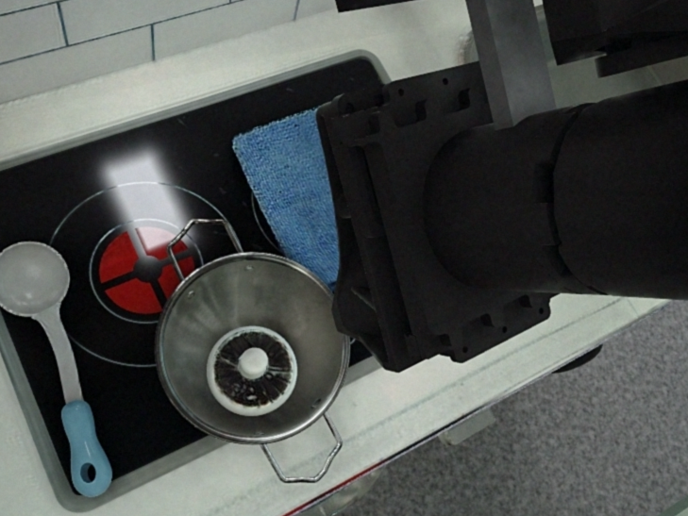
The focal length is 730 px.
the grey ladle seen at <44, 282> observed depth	15.1 inches
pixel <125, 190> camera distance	16.3 inches
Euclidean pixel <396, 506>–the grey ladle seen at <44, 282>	29.7 inches
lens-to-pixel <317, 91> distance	18.3 inches
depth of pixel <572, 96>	23.6 inches
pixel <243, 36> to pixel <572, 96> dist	11.2 inches
